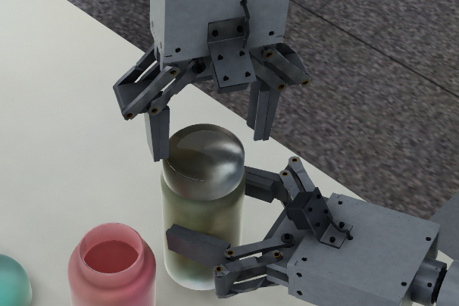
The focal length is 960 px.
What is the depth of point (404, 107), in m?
2.180
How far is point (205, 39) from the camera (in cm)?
67.5
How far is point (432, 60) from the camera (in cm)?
227.5
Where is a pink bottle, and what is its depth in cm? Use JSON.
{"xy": [102, 260], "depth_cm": 86.8}
